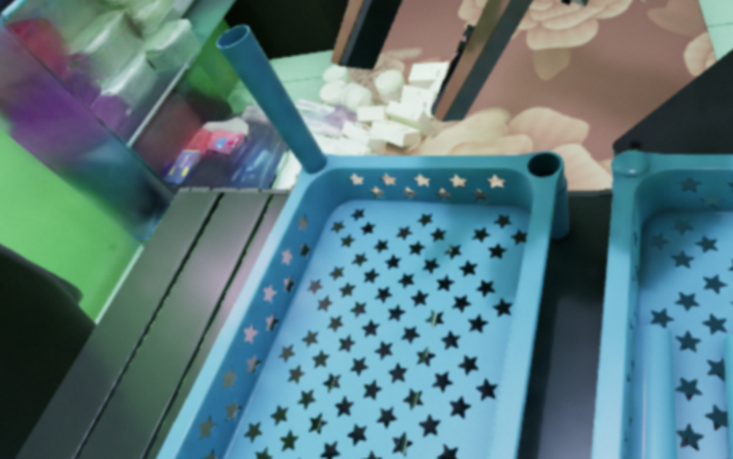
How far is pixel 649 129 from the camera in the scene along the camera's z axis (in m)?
0.521

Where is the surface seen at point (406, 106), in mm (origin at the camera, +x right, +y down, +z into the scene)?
(90, -269, 1149)

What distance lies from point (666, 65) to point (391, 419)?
1.009 metres

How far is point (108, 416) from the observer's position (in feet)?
1.399

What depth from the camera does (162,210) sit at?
117.9 centimetres

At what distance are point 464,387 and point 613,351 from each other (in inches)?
3.18

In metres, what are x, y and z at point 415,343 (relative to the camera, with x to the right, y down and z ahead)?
(0.030, 0.065, 0.326)

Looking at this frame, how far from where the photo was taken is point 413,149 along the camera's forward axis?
1160mm

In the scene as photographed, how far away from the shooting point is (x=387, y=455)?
0.969 ft

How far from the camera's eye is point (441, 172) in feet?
1.165

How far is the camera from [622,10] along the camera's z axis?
117.4 centimetres

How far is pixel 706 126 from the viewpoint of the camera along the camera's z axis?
0.498m

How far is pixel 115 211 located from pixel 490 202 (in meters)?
1.060

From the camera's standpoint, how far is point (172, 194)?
112.3cm

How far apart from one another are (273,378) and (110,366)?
18.0cm

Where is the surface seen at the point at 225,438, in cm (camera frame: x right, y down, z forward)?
(-8.0, 11.8, 33.2)

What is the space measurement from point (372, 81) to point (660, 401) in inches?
47.40

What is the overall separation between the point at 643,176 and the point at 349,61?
0.193 meters
